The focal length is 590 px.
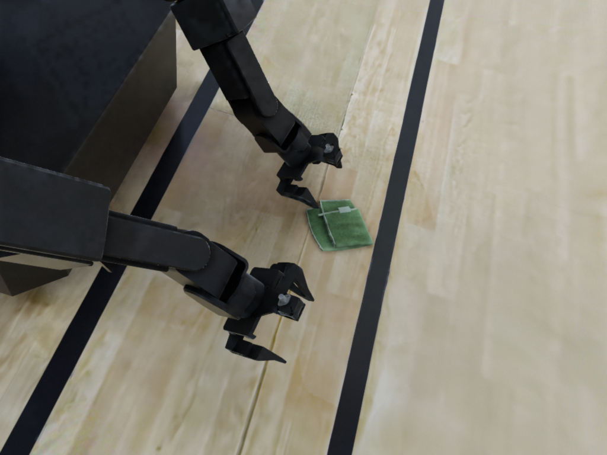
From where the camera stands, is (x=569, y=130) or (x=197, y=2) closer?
(x=197, y=2)

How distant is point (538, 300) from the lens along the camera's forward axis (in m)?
1.15

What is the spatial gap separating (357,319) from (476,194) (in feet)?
1.39

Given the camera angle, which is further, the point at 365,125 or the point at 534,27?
the point at 534,27

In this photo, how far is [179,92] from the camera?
129.5cm

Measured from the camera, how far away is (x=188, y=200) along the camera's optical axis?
114.1cm

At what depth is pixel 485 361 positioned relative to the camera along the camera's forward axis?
1.05 m

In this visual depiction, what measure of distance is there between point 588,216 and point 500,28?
0.63m

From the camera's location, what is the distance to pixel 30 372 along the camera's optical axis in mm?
915

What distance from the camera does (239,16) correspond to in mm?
927

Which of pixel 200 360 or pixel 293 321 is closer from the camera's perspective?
pixel 200 360

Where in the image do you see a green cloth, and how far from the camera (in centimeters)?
(336, 218), 116.3 centimeters

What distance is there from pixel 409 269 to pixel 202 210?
1.364 feet

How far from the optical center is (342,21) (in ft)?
5.02

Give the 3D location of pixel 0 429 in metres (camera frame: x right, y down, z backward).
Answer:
(-0.444, 0.297, -0.863)

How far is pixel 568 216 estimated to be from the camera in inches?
50.39

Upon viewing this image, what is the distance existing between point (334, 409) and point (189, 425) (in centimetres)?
23.1

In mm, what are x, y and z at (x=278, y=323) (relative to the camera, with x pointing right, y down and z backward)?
(-43, 168, -1029)
